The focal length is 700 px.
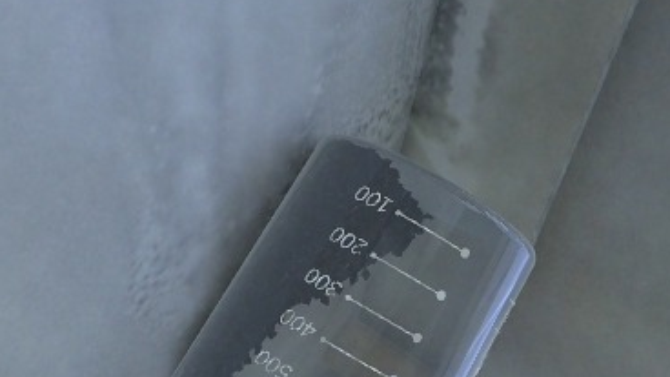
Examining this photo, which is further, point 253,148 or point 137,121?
point 253,148

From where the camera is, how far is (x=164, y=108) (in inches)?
7.21

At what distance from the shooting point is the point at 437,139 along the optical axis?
11.66 inches

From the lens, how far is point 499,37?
0.264 meters

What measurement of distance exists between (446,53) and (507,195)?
0.202ft

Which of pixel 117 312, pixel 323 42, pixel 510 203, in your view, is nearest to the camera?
pixel 117 312

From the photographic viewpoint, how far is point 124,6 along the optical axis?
0.159 m

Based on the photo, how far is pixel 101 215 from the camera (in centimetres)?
18.2

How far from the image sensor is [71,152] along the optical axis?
16.6cm

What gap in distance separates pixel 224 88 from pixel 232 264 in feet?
0.229

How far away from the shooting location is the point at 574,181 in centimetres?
33.1

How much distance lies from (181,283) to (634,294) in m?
0.220

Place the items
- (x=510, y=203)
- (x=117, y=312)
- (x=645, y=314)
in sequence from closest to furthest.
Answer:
(x=117, y=312)
(x=510, y=203)
(x=645, y=314)

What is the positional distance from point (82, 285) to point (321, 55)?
10.1 cm

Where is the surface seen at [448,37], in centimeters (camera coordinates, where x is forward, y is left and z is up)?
(27.8, -4.4, 5.8)

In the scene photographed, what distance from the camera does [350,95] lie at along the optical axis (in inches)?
10.00

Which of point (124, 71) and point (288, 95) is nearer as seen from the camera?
point (124, 71)

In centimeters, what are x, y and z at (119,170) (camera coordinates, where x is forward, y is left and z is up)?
(18.0, 5.4, 0.4)

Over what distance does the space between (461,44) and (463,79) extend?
13 mm

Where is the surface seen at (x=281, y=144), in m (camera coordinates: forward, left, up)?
(0.233, 0.017, 0.014)

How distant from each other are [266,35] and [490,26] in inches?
3.97

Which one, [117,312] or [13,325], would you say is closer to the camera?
[13,325]

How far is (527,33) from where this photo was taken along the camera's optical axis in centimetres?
25.7
